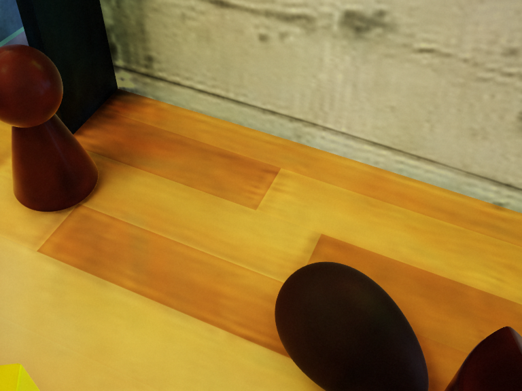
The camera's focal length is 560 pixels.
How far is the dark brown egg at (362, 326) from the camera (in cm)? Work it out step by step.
Real size ≈ 4.4 cm
Edges: (275, 326), (411, 326)
Size in the image = 411 − 275 = 136 px
Depth = focal length × real size ÷ size in the image = 560 × 4.4 ÷ 136 = 18.1 cm
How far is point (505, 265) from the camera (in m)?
0.235
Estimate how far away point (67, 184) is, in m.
0.244
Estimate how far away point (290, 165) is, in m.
0.272
